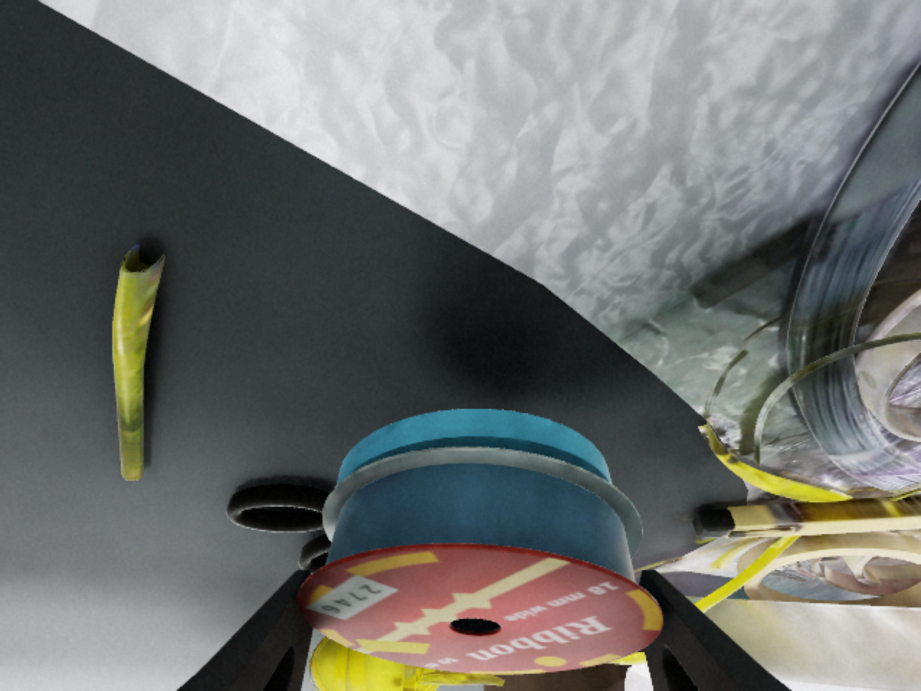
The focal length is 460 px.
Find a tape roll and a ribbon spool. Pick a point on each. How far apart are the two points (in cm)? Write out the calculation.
Tape roll: pixel (874, 589), depth ≈ 27.1 cm
Ribbon spool: pixel (455, 537), depth ≈ 8.0 cm
Offset across the image ≈ 27.0 cm
Depth offset = 27.1 − 8.0 = 19.1 cm
Straight-line distance = √(offset across the image² + depth offset²) = √(27.0² + 19.1²) = 33.1 cm
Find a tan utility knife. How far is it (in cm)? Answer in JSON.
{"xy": [836, 516], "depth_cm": 21.2}
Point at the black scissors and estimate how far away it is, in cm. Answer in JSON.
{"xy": [300, 521], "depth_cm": 21.3}
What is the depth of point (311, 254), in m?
0.123
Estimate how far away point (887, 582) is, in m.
0.272
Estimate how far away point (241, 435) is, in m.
0.179
